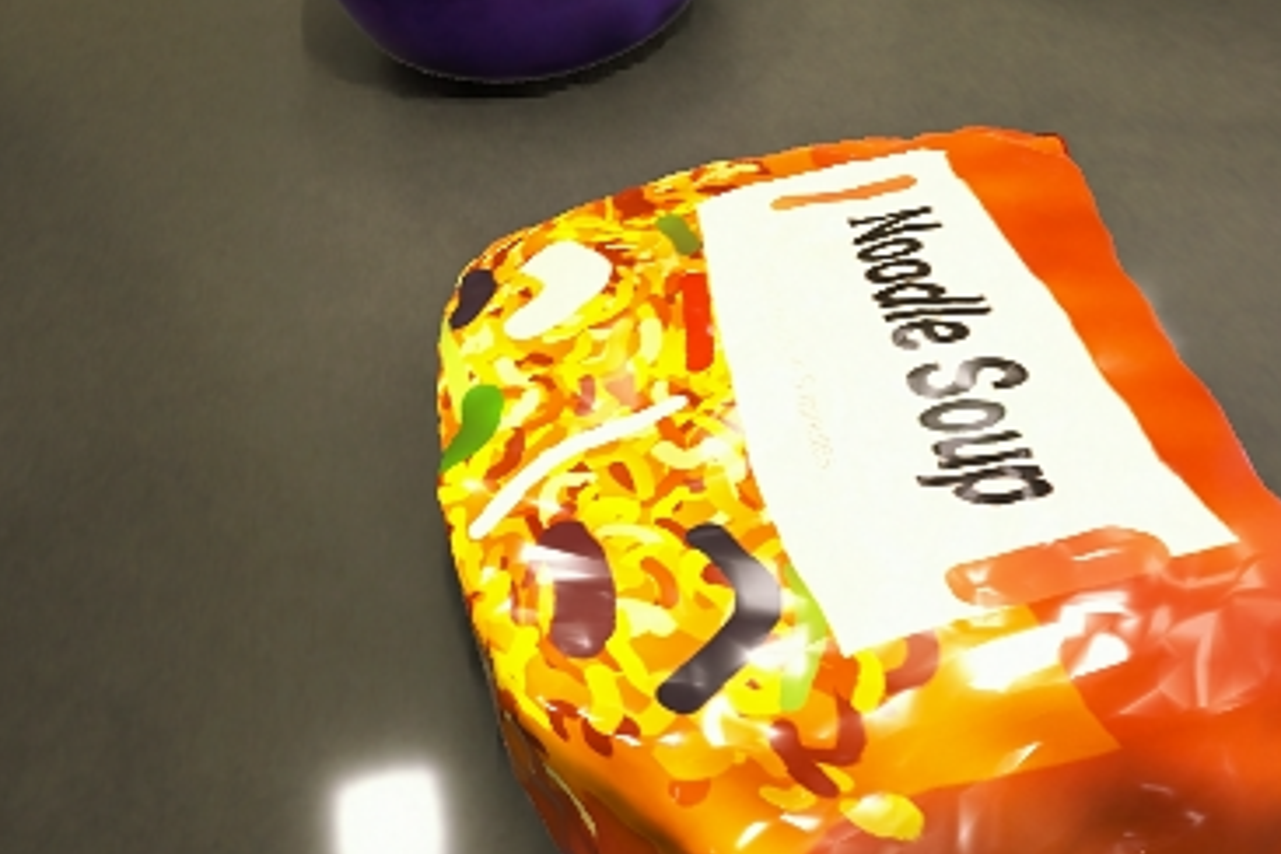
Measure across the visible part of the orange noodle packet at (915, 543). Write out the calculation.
Actual size: about 12.4 cm
Opposite edges: (466, 610), (1270, 491)
Apparent size = sqrt((1270 - 466)^2 + (610 - 491)^2) = 813 px
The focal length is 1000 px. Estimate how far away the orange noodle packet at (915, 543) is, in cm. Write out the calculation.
Distance from the camera = focal length * actual size / apparent size = 1000 * 12.4 / 813 = 15.3 cm
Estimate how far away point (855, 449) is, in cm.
16.3
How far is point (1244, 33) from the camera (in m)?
0.278
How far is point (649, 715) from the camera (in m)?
0.146
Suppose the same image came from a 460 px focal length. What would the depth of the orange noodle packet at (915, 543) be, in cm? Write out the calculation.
Distance from the camera = focal length * actual size / apparent size = 460 * 12.4 / 813 = 7.0 cm
